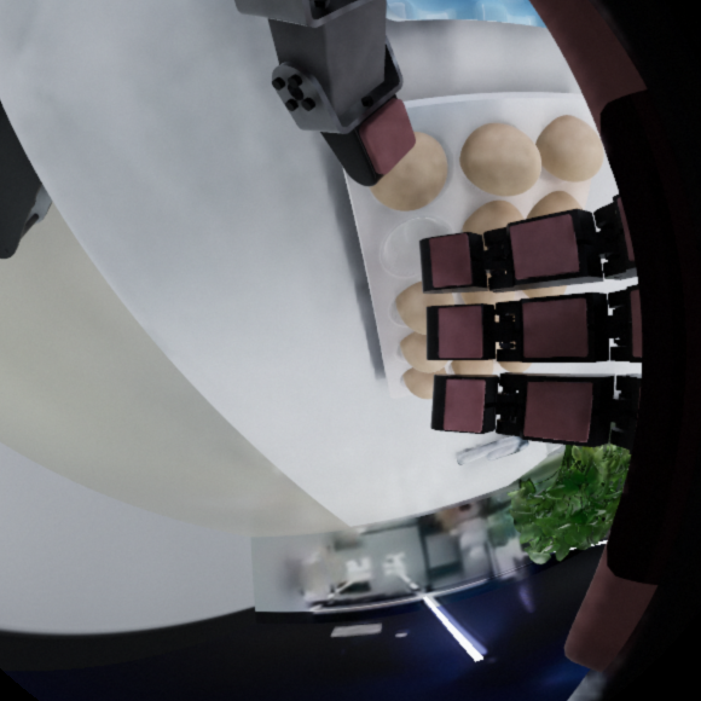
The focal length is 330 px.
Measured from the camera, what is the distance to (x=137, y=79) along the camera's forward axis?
101mm

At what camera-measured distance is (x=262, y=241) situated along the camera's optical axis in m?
0.20

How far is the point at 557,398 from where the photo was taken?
11.5 centimetres

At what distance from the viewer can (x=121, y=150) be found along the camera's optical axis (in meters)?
0.13

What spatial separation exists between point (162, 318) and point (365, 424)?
322mm

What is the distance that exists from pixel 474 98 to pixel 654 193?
12.3cm

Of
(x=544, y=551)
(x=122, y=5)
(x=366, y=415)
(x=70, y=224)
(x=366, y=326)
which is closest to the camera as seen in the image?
(x=122, y=5)

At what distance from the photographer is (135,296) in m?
0.22

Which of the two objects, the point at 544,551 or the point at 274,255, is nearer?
the point at 274,255

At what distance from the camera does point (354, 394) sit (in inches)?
15.47

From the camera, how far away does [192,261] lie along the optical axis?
206 millimetres

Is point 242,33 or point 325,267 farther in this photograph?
point 325,267

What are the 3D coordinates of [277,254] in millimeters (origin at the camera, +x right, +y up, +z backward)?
(-50, 66, -215)

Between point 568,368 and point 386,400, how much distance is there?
1.048 ft

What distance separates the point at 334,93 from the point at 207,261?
0.17 meters

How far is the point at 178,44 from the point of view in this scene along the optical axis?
0.305 feet

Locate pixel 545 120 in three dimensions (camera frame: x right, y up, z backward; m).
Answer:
(0.113, 0.123, -0.129)
